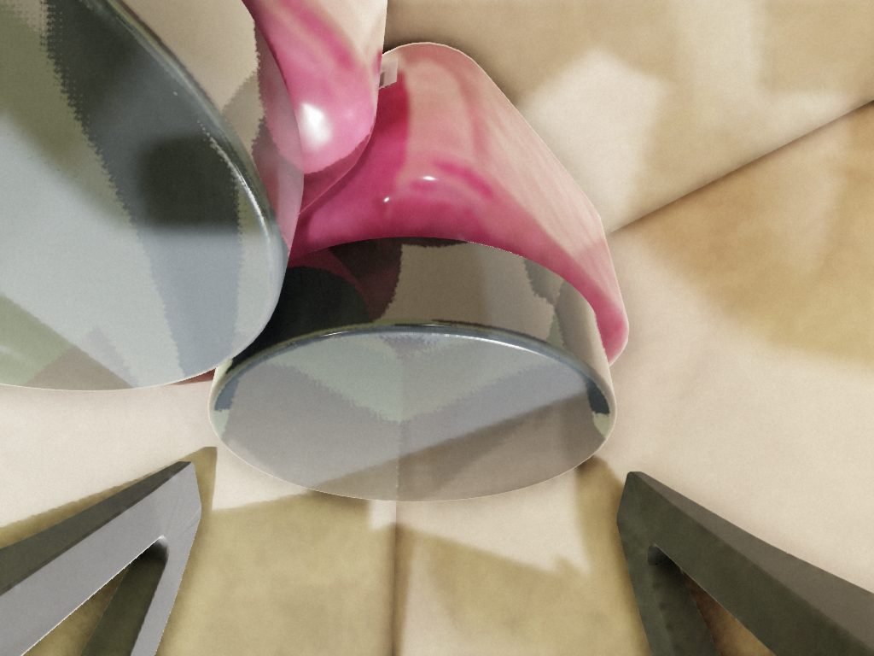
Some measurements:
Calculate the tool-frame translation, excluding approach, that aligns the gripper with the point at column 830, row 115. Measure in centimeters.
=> You'd move 10.2 centimeters to the right and 7.1 centimeters up.
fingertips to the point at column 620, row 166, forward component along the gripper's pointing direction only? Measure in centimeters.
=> That'd be 5.6 centimeters.
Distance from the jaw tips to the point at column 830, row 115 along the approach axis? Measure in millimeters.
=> The point at column 830, row 115 is 48 millimeters ahead.
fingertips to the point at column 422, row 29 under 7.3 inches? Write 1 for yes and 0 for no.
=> 1
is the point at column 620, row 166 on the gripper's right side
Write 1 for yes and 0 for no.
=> 1
